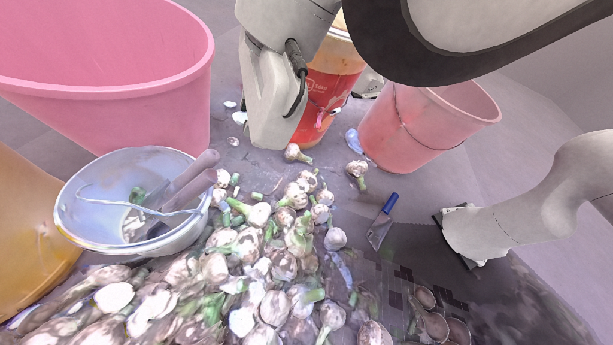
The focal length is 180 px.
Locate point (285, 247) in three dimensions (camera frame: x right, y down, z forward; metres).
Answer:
(-0.042, 0.153, 0.370)

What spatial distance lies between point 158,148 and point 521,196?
806mm

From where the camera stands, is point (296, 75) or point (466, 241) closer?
point (296, 75)

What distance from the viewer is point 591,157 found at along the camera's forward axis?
344 millimetres

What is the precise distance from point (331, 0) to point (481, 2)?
126 mm

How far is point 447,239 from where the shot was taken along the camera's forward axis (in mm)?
562

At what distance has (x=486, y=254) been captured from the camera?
1.682 feet

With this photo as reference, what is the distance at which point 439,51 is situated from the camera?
77 mm

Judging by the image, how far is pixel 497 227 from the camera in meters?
0.464

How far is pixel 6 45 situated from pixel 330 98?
0.524 meters

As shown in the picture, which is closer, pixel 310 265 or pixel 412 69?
pixel 412 69

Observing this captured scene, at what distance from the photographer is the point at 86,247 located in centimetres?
22.4

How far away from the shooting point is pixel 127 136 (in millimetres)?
281

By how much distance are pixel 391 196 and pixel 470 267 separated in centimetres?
29.4

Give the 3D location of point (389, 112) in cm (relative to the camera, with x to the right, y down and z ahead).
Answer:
(23.8, -17.2, 51.8)

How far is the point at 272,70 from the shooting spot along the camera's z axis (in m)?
0.151

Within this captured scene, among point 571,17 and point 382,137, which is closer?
point 571,17
